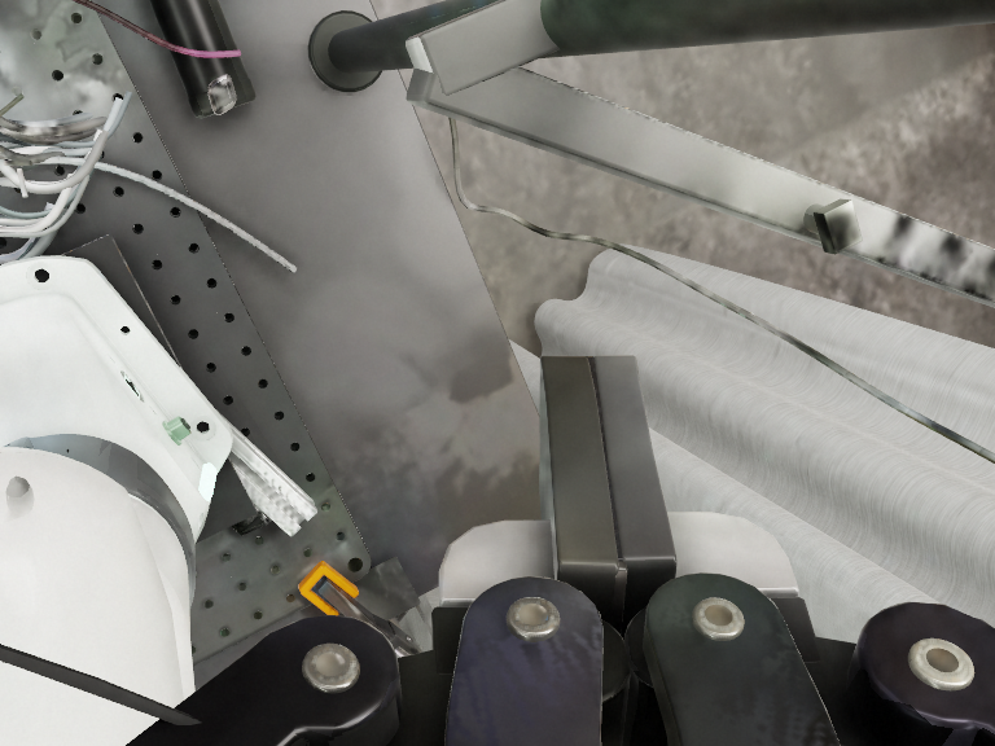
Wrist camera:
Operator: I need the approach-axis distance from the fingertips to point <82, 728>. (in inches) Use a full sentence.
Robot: In the pointing direction, the distance still to close between the jaws and point <82, 728> is 3.5 in.
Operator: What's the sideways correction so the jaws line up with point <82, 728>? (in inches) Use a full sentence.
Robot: The left-right offset of point <82, 728> with respect to the end effector is 5.3 in left.
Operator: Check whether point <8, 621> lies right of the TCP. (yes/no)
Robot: no
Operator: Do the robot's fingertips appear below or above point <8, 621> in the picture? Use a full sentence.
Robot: In the picture, the robot's fingertips are above point <8, 621>.
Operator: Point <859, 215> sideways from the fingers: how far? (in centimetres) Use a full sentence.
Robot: The left/right gap between the gripper fingers and point <859, 215> measures 12.0 cm right.
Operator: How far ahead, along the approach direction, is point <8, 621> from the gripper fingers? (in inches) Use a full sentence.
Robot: Depth-wise, along the approach, point <8, 621> lies in front of the fingers by 3.8 in.
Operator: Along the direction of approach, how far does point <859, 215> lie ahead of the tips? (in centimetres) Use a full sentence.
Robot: The fingertips would draw level with point <859, 215> after a forward move of 23.8 cm.
